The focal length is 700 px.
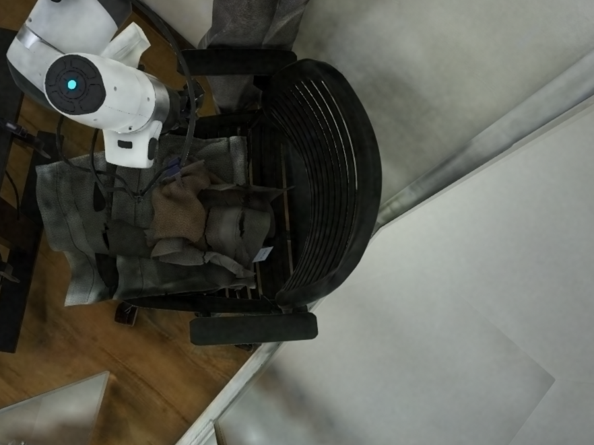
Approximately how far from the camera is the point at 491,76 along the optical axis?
1121mm

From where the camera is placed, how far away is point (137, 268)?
1.513 meters

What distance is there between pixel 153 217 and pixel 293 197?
32.5 cm

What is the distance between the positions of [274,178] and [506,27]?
0.742 meters

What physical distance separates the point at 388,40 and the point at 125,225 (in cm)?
67.6

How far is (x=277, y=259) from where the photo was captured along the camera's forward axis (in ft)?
5.237

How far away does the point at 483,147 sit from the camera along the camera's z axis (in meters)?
1.314

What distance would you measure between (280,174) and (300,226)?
133mm

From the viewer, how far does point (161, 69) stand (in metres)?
2.105

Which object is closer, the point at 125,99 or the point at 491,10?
the point at 125,99

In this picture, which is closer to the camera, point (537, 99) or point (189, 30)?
point (537, 99)

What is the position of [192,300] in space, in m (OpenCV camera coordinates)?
(-0.227, 0.170, 1.517)

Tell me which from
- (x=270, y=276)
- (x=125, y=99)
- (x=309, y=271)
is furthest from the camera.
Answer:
(x=270, y=276)

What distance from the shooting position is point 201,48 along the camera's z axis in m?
1.609

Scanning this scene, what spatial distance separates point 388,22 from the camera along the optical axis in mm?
1208

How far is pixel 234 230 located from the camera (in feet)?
4.814

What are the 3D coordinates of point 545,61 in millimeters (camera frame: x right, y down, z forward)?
(357, -232, 1004)
